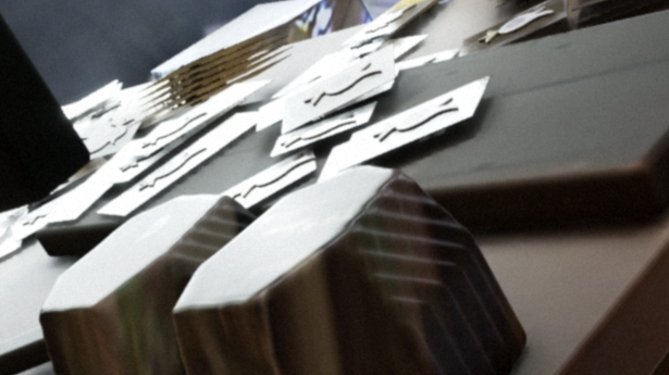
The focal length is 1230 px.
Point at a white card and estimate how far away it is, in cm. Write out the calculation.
Position in the image: (368, 140)
Endpoints: (344, 154), (482, 95)
Span in pixels = √((482 − 344)² + (154 − 95)²) = 150 px
Real span ≈ 6.2 cm
Distance from the camera = focal length × real span / span in pixels = 1230 × 6.2 / 150 = 50.8 cm
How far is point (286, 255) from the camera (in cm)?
30.5
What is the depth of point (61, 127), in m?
0.406
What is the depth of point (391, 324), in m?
0.300
